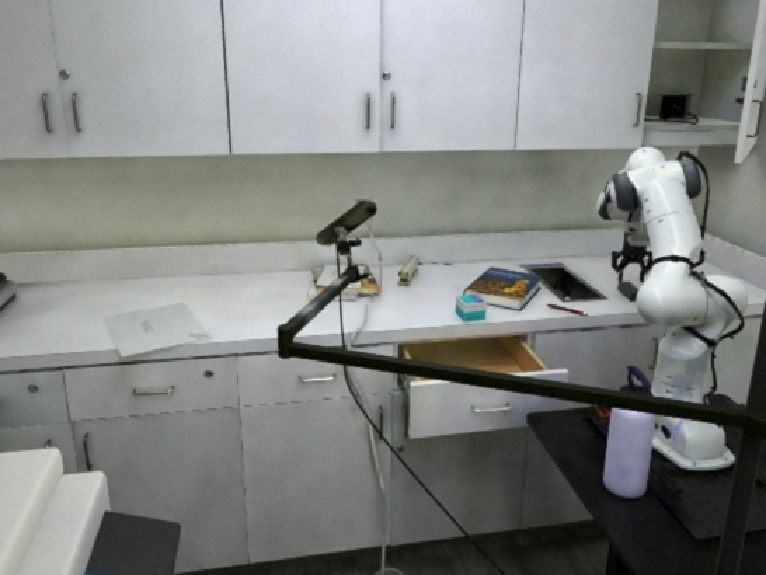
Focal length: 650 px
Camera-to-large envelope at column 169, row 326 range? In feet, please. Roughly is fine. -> Approx. 6 ft
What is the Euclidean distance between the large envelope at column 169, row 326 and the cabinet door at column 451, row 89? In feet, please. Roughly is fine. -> Approx. 4 ft
